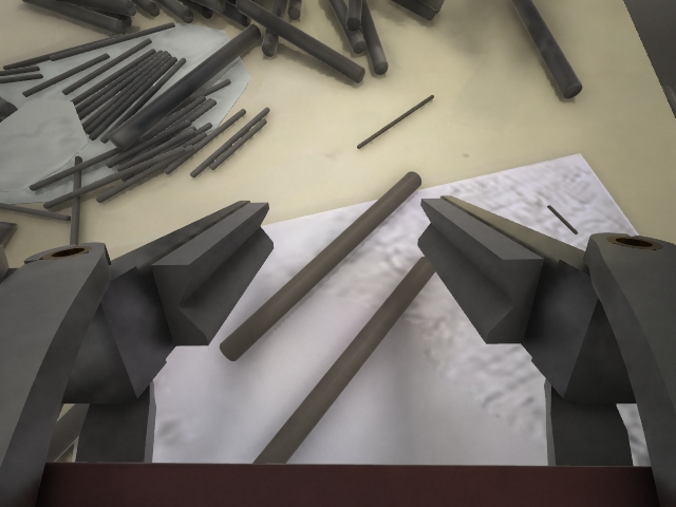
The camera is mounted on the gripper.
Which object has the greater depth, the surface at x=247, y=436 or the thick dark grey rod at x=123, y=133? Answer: The thick dark grey rod at x=123, y=133.
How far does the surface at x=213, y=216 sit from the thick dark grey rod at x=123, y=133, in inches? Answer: 5.8 in.
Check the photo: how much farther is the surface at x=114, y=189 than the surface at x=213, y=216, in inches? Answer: 3.4 in.
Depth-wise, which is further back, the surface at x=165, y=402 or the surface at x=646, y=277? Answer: The surface at x=165, y=402.
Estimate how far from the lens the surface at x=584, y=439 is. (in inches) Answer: 1.7 in.
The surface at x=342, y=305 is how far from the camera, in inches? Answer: 5.6 in.
